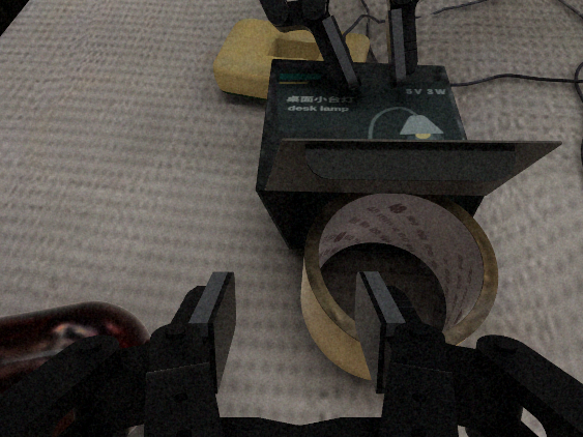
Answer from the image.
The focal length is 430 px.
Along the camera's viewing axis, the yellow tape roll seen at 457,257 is 22.5 centimetres out.
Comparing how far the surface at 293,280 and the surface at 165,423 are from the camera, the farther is the surface at 293,280.
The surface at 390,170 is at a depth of 14.9 centimetres.
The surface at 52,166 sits 30.7 centimetres from the camera.
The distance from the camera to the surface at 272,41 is 33.7 centimetres.
